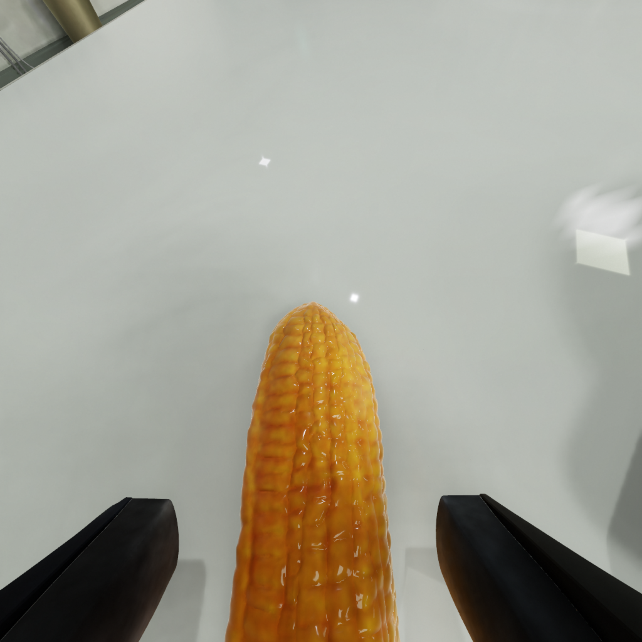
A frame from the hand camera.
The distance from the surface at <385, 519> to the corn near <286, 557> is 0.025 m.
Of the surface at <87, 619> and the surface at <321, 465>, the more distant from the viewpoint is the surface at <321, 465>.
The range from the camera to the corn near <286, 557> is 0.054 m.
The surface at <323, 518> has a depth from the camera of 0.056 m.
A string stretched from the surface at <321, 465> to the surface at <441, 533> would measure 0.034 m.
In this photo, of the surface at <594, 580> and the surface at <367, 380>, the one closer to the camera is the surface at <594, 580>.
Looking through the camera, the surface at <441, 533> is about 0.061 m away.
